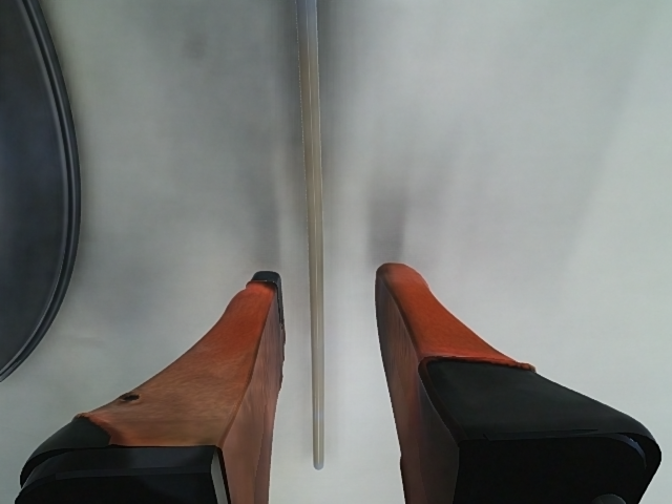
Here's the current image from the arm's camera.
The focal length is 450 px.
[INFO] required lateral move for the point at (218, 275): left
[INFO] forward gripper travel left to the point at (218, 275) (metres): 0.02
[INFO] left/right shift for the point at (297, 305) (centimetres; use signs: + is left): 1
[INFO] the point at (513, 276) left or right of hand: right
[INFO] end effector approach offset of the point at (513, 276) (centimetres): 2
